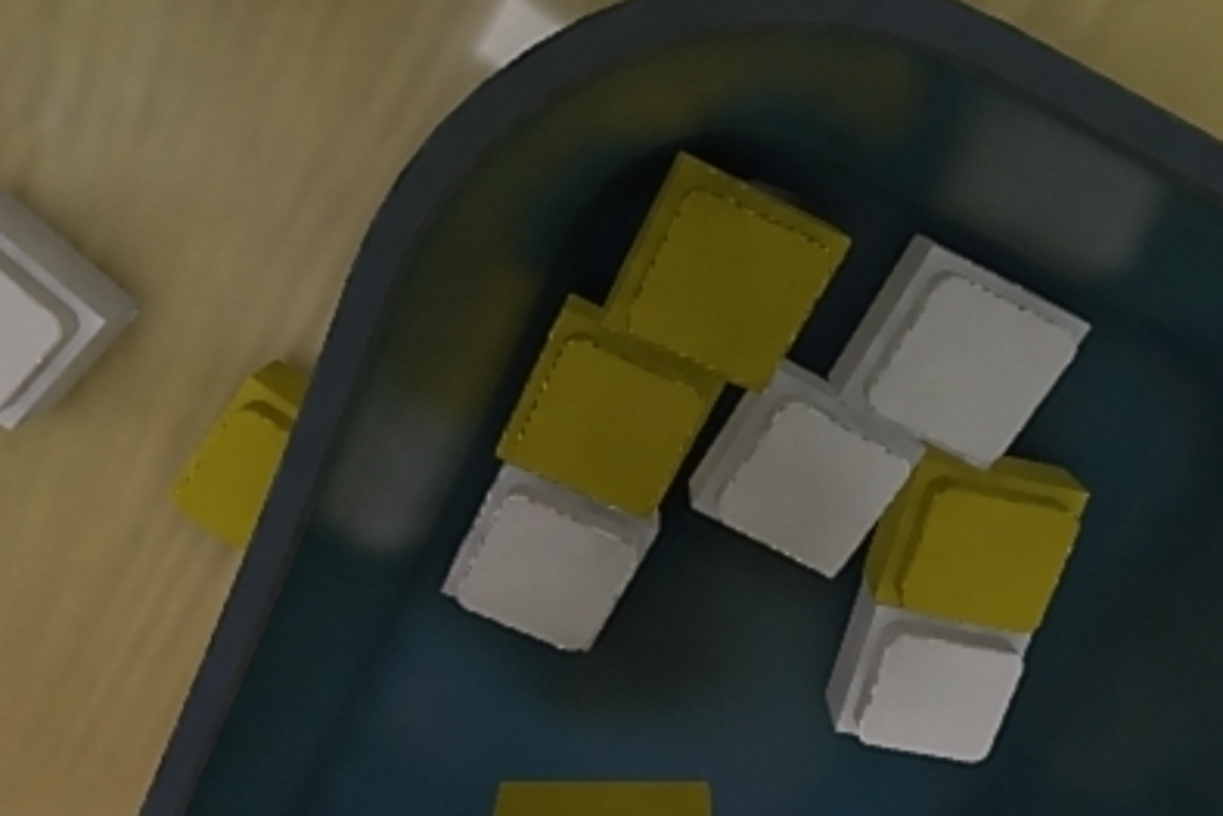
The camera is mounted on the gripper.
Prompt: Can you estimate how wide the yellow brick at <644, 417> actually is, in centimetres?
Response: ~3.2 cm

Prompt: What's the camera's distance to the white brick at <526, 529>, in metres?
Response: ~0.129 m

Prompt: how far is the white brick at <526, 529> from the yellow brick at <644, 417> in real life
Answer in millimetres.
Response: ~31 mm

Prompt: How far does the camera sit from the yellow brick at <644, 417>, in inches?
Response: ~4.9 in

